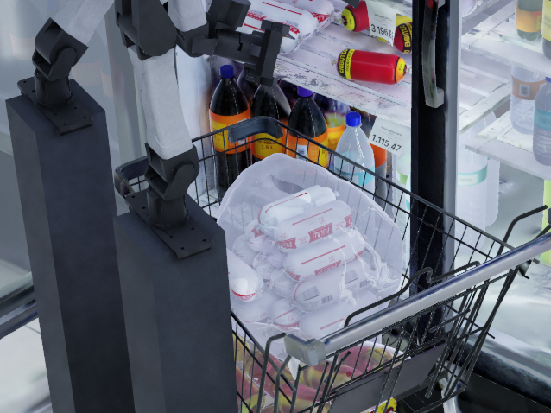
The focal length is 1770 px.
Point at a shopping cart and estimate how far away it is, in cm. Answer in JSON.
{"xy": [390, 380], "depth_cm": 320.4}
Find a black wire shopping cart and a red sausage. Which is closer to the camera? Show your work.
Black wire shopping cart: at (379, 320), depth ~ 281.4 cm
Red sausage: at (374, 64), depth ~ 354.2 cm
Comparison: 281.4 < 354.2
Closer to the camera: black wire shopping cart
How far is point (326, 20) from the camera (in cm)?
376.0
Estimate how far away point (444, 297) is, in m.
2.877
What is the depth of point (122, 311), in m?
3.534
